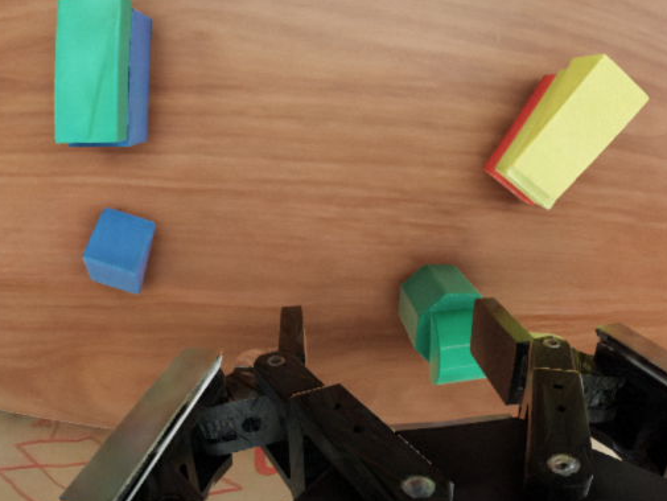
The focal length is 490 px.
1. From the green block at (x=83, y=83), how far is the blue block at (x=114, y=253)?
The 3D distance between the green block at (x=83, y=83) and the blue block at (x=114, y=253) comes to 8.3 centimetres.
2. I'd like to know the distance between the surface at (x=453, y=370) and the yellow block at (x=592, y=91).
A string stretched from the surface at (x=453, y=370) to the yellow block at (x=592, y=91) would measure 13.1 centimetres.
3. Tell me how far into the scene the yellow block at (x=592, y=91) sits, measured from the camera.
The range from the camera to the yellow block at (x=592, y=91) is 17.6 centimetres.
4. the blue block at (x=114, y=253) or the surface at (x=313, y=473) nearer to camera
Out of the blue block at (x=114, y=253) and the surface at (x=313, y=473), closest to the camera is the surface at (x=313, y=473).
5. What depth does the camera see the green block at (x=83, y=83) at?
From where the picture was taken, the green block at (x=83, y=83) is about 16.7 centimetres away.
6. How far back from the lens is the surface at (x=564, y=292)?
Measured from the camera, the surface at (x=564, y=292) is 25.9 centimetres away.
